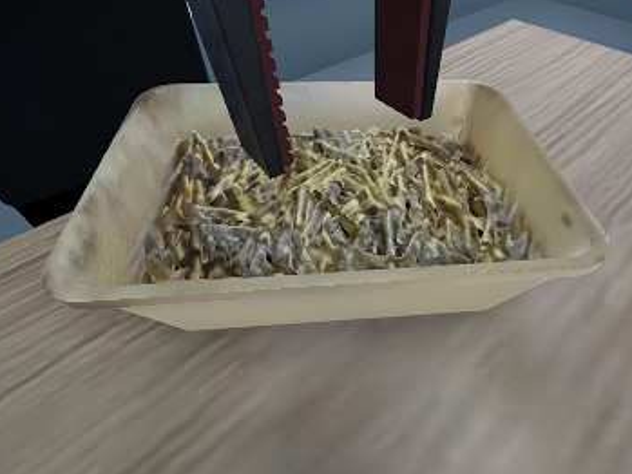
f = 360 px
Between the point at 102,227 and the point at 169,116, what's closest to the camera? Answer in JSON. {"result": "point at 102,227"}
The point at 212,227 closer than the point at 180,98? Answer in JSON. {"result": true}
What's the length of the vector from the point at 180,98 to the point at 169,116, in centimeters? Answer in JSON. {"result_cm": 1.0}
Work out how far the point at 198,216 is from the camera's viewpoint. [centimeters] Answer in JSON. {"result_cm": 15.6}
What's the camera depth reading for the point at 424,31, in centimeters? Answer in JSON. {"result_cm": 9.8}
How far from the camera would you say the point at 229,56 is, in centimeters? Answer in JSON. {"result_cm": 7.9}
